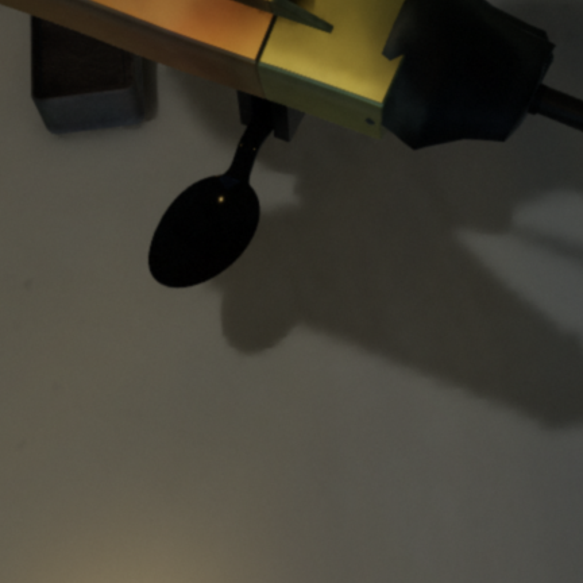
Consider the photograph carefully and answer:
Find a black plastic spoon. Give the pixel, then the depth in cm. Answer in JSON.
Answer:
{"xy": [230, 217], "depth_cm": 36.9}

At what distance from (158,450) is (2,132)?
186 mm

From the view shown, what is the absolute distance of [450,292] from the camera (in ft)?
1.403

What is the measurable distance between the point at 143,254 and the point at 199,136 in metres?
0.069

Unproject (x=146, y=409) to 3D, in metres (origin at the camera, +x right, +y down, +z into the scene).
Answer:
(-0.063, 0.051, 0.411)

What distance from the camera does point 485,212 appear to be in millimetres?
444

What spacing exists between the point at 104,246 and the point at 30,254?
3.5 centimetres

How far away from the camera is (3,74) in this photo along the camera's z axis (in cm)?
48.7

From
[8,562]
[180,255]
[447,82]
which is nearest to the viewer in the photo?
[447,82]

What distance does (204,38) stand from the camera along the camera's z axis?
18.1 cm

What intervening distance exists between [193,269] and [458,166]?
165 millimetres

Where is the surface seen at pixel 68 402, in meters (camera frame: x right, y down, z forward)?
(-0.098, 0.049, 0.413)

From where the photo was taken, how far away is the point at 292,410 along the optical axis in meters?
0.408

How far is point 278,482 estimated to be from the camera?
0.395m

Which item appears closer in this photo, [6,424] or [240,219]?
[240,219]

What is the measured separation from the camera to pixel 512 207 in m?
0.444

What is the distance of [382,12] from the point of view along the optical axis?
0.176m

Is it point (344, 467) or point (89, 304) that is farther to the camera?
point (89, 304)
